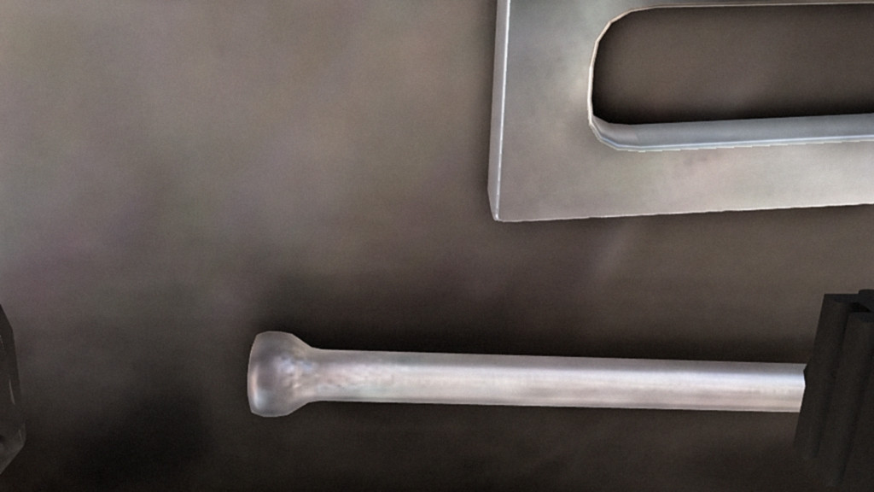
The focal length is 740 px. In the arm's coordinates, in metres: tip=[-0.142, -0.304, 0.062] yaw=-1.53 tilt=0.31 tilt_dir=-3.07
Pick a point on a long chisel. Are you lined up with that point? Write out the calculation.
Long chisel: pixel (638, 383)
Going straight down, the gripper lands at: (418, 138)
Error right in the picture ≈ 0.036 m
Error up in the picture ≈ -0.040 m
Picture right, in the arm's axes = (cos(yaw), sin(yaw)) = (cos(-1.53), sin(-1.53)) = (0.041, -0.999)
Picture up, in the arm's axes = (-sin(yaw), cos(yaw)) = (0.999, 0.041)
Move = error right × picture right + error up × picture up = 0.036 × (0.041, -0.999) + (-0.040) × (0.999, 0.041) = (-0.038, -0.038) m
Target = tip + move = (-0.142, -0.304) + (-0.038, -0.038) = (-0.180, -0.342) m
Length of the move = √((-0.038)² + (-0.038)²) = 0.054 m
Lined up (within 0.02 m)? 0.054 ≥ 0.02, so no
